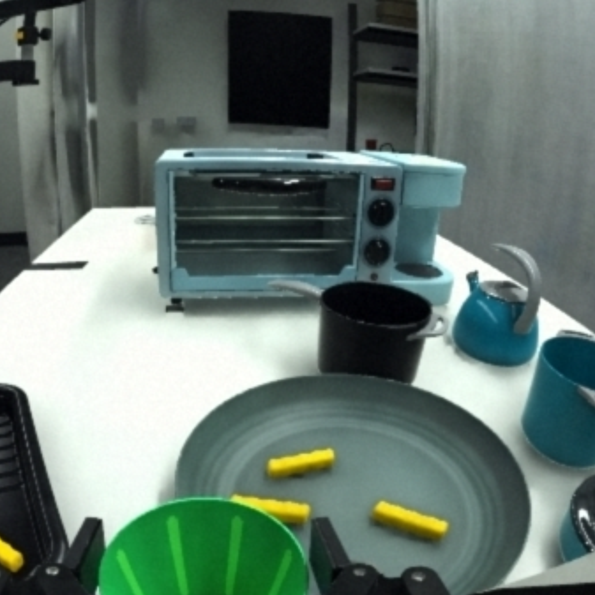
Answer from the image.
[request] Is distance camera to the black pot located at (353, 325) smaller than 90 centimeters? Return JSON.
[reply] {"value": true}
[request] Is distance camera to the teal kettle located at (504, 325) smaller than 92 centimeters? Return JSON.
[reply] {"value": true}
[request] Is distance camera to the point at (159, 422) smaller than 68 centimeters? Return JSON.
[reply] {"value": true}
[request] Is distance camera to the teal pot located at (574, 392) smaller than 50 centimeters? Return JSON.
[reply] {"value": true}
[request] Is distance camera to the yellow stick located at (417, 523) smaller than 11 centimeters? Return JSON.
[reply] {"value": false}
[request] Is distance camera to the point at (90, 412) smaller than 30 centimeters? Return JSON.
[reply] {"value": false}
